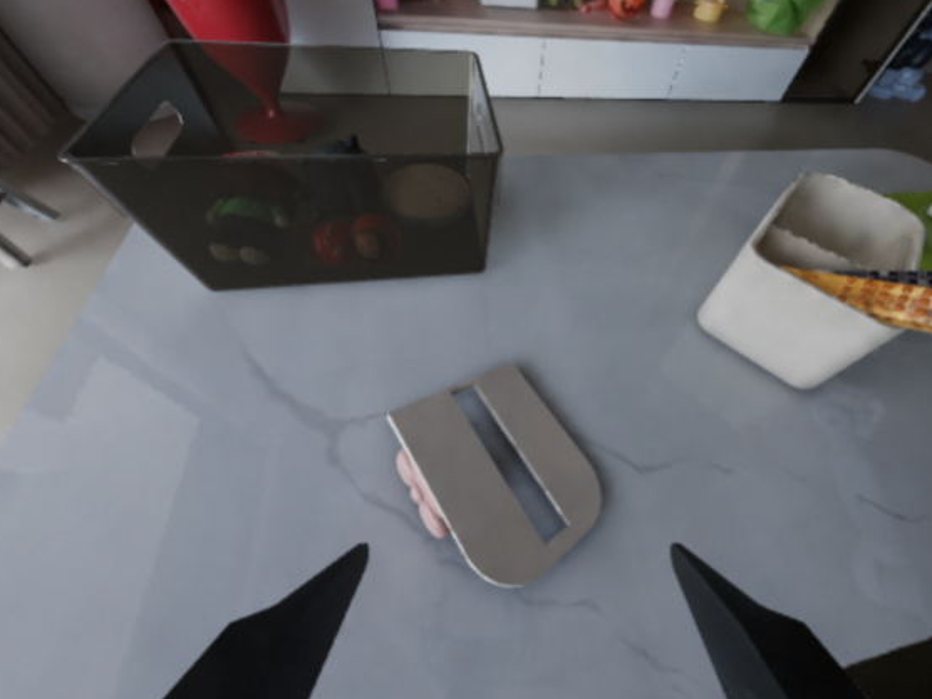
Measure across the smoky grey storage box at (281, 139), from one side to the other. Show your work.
Real size: about 23.7 cm
Edge pixels: (276, 287), (285, 43)
Apparent size = sqrt((285 - 276)^2 + (287 - 43)^2) = 244 px
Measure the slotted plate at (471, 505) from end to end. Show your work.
Real size: about 14.0 cm
Edge pixels: (430, 394), (558, 559)
Apparent size = sqrt((558 - 430)^2 + (559 - 394)^2) = 209 px
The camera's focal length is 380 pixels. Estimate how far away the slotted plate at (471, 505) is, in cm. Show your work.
Distance = focal length * real size / apparent size = 380 * 14.0 / 209 = 25.5 cm
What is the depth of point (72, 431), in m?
0.276
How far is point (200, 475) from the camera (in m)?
0.267
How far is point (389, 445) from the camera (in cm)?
29.2
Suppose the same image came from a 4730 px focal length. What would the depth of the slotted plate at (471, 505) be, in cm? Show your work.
Distance = focal length * real size / apparent size = 4730 * 14.0 / 209 = 316.8 cm
